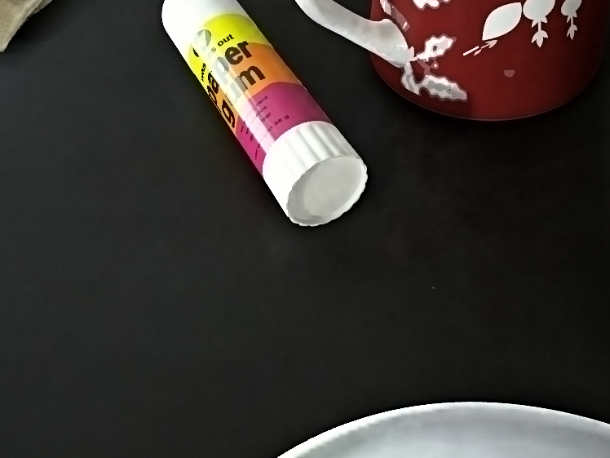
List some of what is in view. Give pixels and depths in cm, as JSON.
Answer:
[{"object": "glue stick", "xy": [259, 118], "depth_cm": 25.2}]

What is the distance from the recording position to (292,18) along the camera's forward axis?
0.334 meters

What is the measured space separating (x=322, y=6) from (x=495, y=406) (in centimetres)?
14.0

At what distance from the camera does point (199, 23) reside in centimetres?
28.6

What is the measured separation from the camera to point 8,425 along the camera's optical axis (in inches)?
8.42

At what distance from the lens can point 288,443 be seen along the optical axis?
0.672ft

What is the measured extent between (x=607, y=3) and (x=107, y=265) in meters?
0.195

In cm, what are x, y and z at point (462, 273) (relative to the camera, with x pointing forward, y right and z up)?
(23.9, 5.1, -1.5)

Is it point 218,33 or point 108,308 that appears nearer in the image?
point 108,308

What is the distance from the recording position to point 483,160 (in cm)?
27.1

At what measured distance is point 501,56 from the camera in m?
0.261

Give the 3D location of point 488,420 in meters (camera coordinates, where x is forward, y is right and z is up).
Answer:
(0.186, 0.047, -0.049)

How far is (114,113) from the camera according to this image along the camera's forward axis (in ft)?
0.984

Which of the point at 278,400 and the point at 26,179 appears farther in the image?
the point at 26,179

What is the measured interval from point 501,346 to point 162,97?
0.550 ft

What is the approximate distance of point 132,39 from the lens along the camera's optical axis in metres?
0.331

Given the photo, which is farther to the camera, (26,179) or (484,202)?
(26,179)

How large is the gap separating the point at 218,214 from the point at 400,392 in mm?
92
